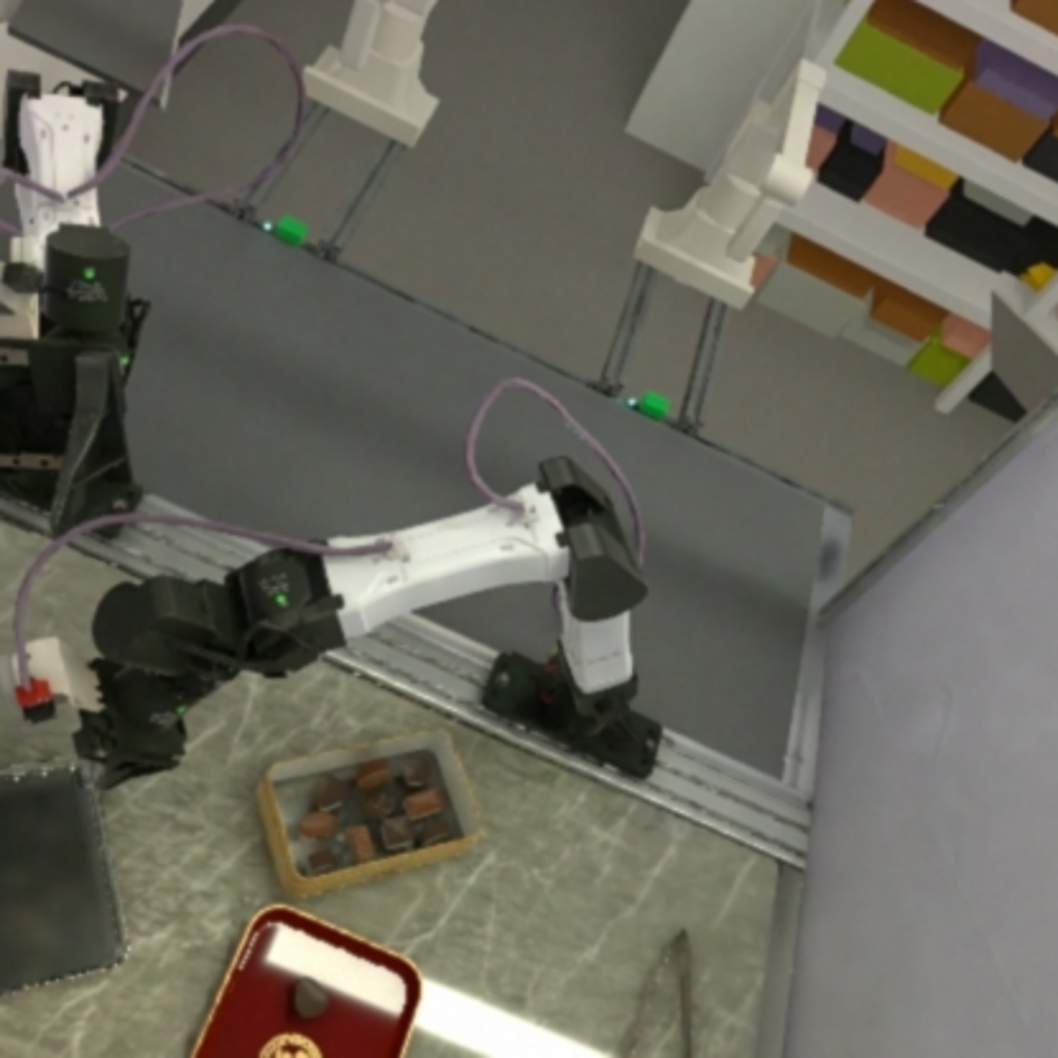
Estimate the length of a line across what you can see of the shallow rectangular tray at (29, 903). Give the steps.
Physical size ≈ 19.6 cm
Edge pixels: (15, 764), (57, 983)
Size in the image = √((57 - 15)² + (983 - 764)²) = 223 px
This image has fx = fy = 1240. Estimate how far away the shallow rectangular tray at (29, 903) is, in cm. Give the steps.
Distance = focal length · physical size / size in the image = 1240 · 19.6 / 223 = 109.0 cm
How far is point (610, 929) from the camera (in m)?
1.232
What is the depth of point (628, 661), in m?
1.180
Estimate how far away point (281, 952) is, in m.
1.106
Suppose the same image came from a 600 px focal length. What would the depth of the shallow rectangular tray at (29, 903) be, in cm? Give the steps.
Distance = focal length · physical size / size in the image = 600 · 19.6 / 223 = 52.7 cm
